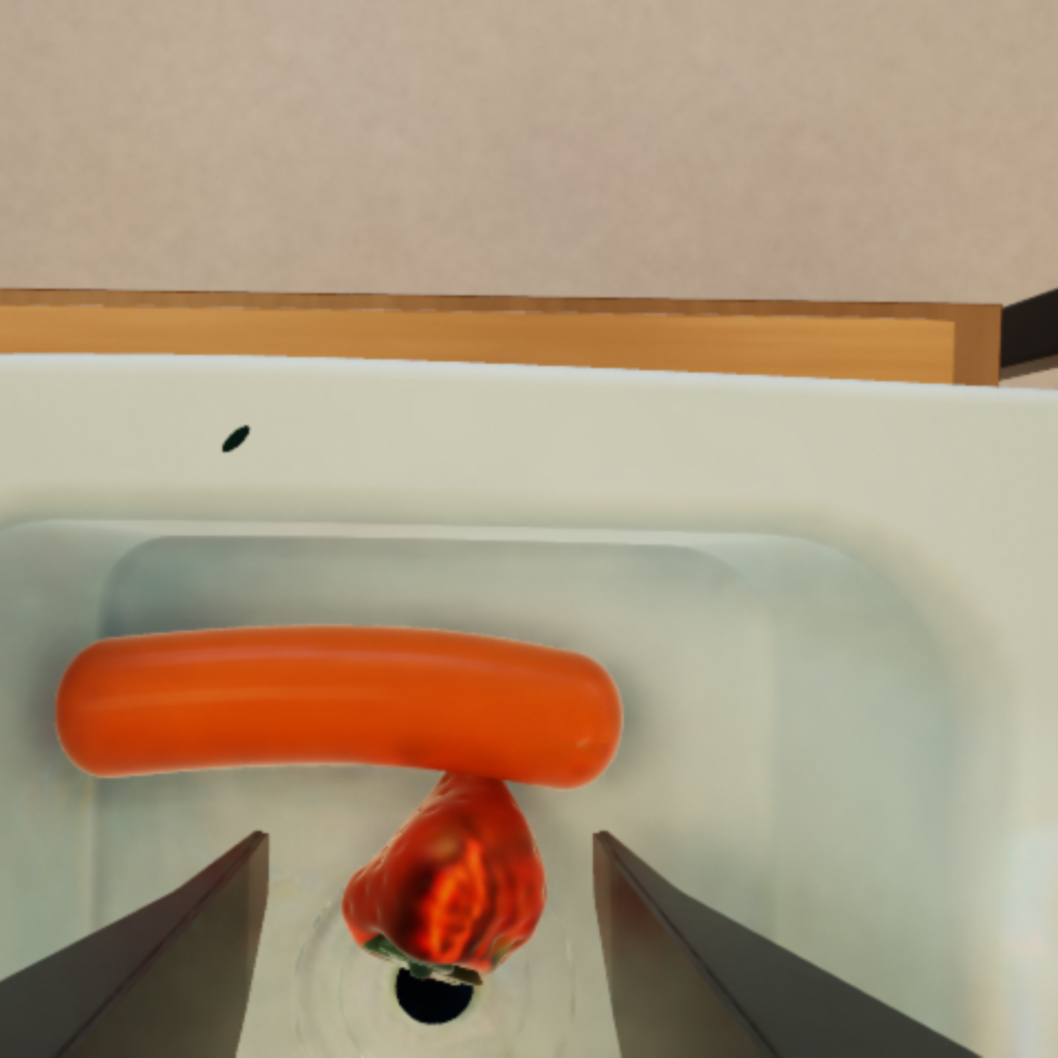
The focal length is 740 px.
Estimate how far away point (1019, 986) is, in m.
0.11
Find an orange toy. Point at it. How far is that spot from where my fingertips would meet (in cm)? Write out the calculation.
Where the fingertips would meet: pixel (430, 865), depth ≈ 13.4 cm
Orange toy: pixel (272, 699), depth ≈ 13.6 cm
Ahead = object depth - fingertip depth = 13.6 - 13.4 = 0.2 cm
Right of the fingertips ≈ -2.9 cm
Down from the fingertips ≈ -3.0 cm
Distance = √(ahead² + right² + down²) = √(0.2² + (-2.9)² + (-3.0)²) = 4.2 cm
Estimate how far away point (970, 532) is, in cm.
10.5
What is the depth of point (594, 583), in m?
0.16
